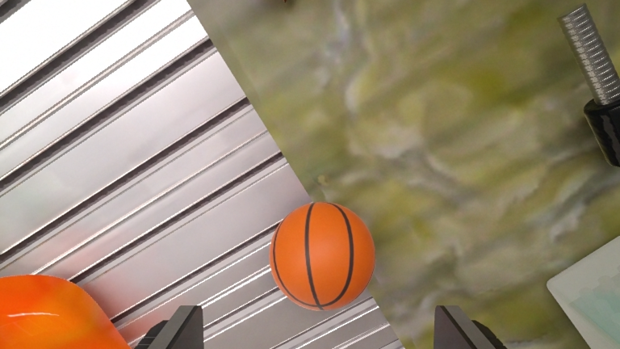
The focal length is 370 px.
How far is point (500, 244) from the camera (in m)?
0.248
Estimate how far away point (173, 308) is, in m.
0.265
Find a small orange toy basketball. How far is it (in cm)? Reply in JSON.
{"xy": [327, 241], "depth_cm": 19.0}
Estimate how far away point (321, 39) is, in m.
0.218
